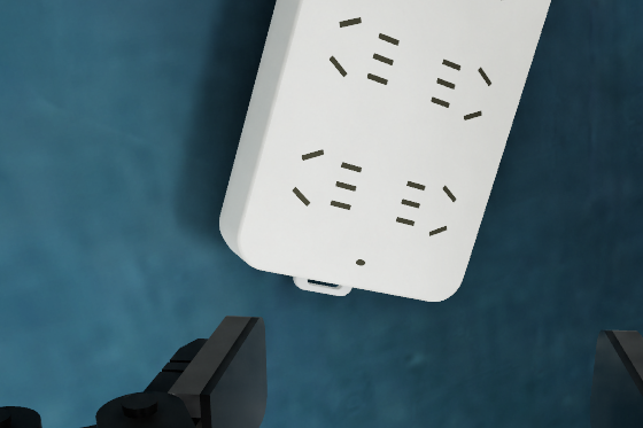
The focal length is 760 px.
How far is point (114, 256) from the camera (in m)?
0.25
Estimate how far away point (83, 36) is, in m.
0.23
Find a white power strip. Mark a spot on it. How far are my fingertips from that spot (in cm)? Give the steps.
Where the fingertips would meet: at (428, 368), depth ≈ 15.3 cm
White power strip: at (386, 191), depth ≈ 26.1 cm
Forward = object depth - fingertip depth = 26.1 - 15.3 = 10.8 cm
Right of the fingertips ≈ -1.2 cm
Down from the fingertips ≈ -4.8 cm
Total distance = √(forward² + right² + down²) = √(10.8² + (-1.2)² + (-4.8)²) = 11.9 cm
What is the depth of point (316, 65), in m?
0.24
